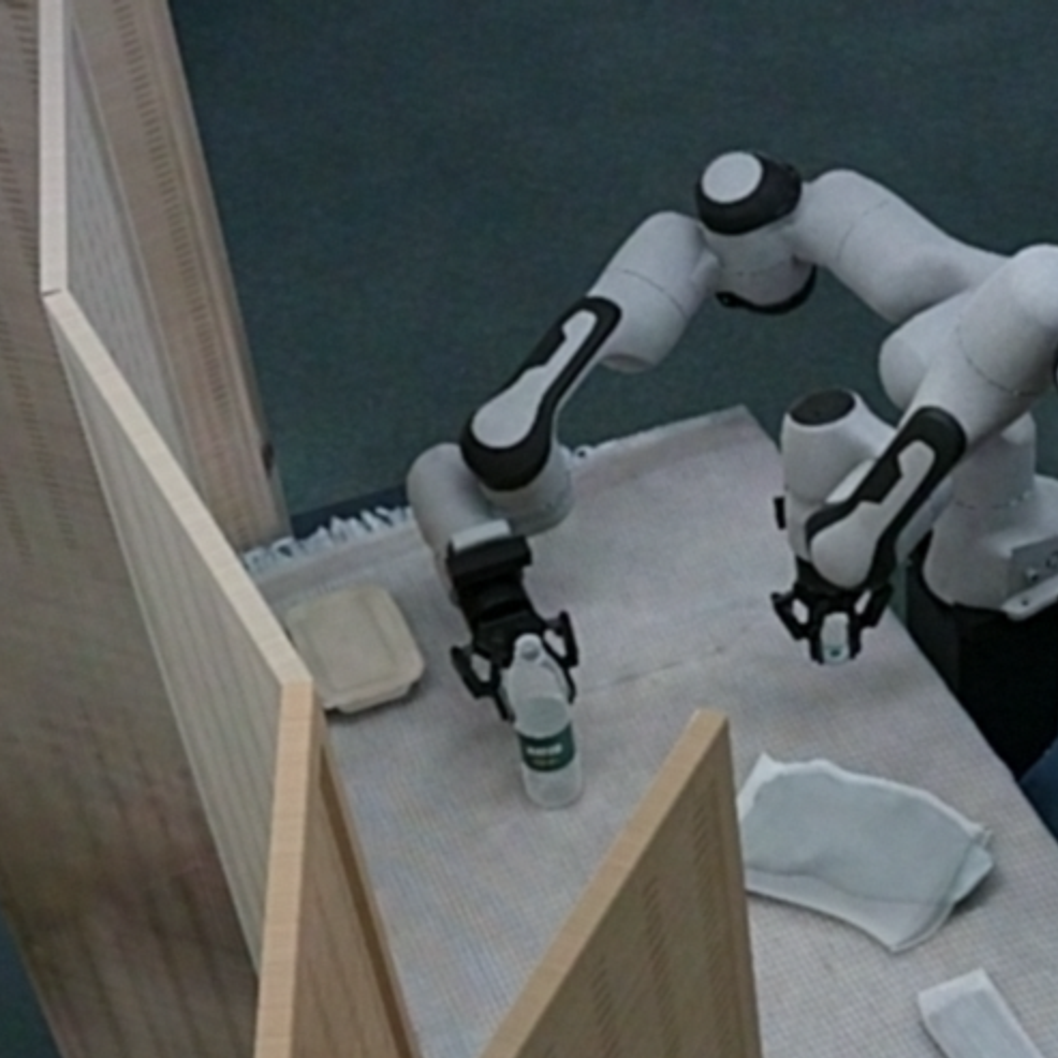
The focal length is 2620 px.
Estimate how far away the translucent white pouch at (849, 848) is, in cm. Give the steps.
Real span ≈ 15.1 cm
Opposite edges: (823, 911), (879, 779)
Span in pixels = √((879 - 823)² + (911 - 779)²) = 143 px
Depth = focal length × real span / span in pixels = 2620 × 15.1 / 143 = 276.7 cm
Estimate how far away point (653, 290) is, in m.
2.921
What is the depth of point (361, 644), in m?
3.011
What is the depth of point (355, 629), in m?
3.029
